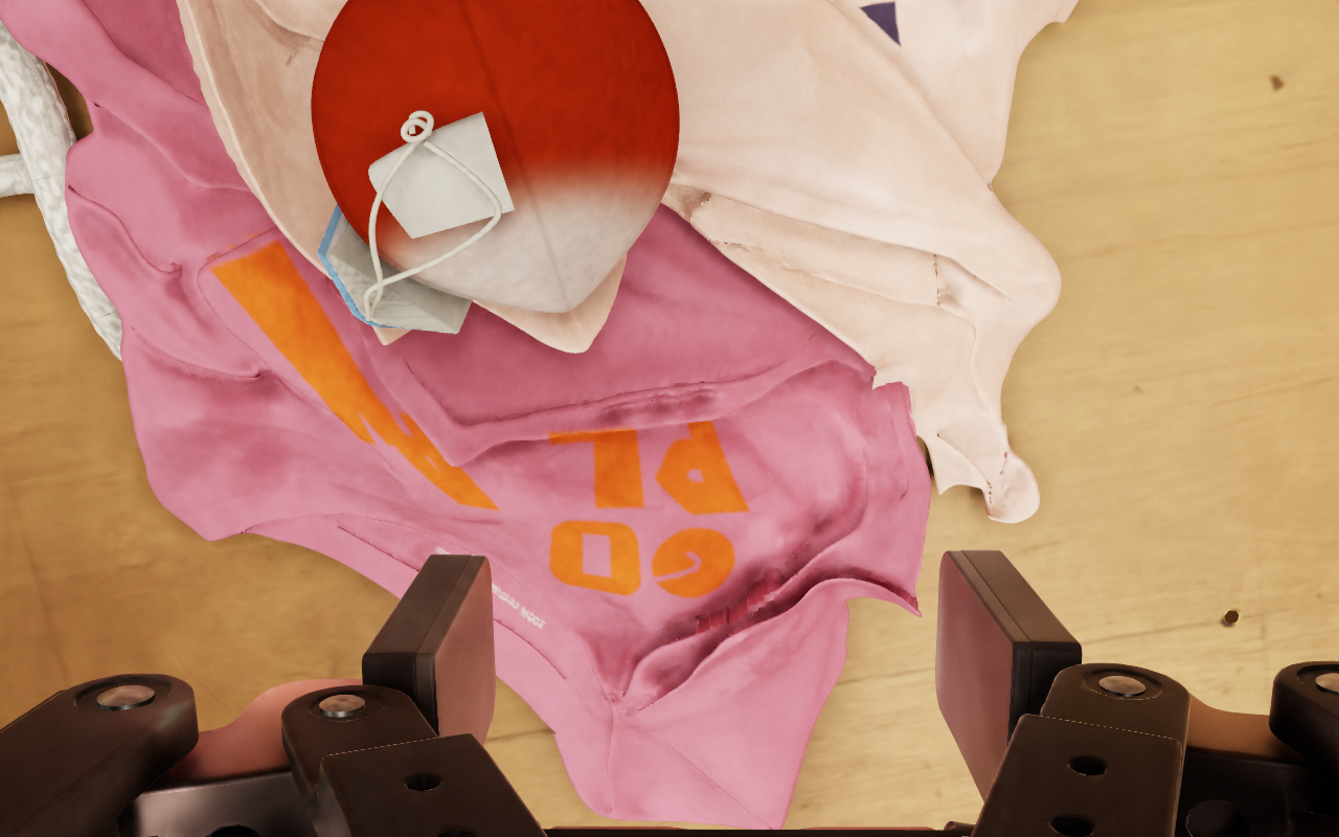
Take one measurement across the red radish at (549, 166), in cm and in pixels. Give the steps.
True span ~ 7.2 cm
Edges: (321, 166), (674, 166)
Span in pixels = 674 - 321 = 353 px
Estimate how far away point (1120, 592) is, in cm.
40.8
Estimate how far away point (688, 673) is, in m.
0.368
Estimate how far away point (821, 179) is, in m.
0.320
